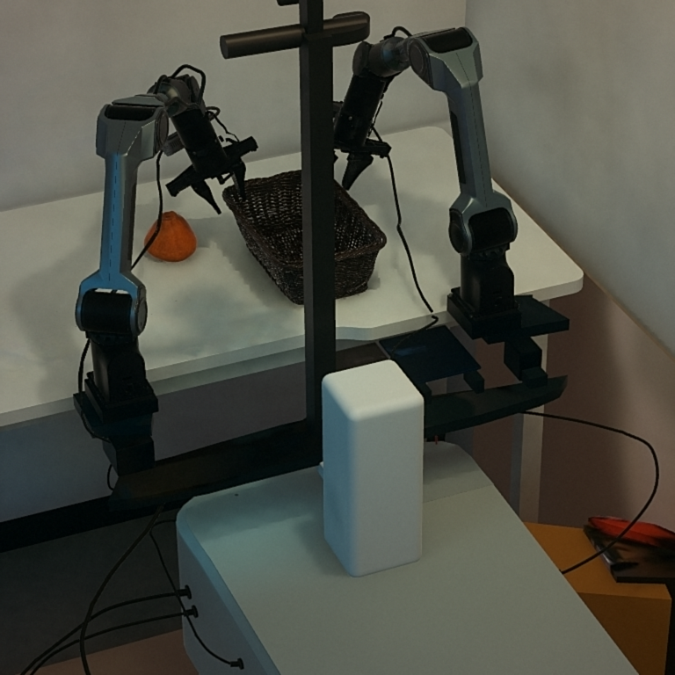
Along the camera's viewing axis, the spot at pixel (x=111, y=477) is 4.2 m out.
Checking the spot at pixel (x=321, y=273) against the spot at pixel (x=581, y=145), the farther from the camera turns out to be the spot at pixel (x=581, y=145).
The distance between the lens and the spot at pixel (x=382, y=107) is 4.0 m.
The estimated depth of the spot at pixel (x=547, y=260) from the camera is 3.6 m.
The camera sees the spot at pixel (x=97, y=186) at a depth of 3.9 m.
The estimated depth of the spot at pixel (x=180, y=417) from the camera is 4.2 m.
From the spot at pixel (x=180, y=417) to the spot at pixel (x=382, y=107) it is 0.7 m.
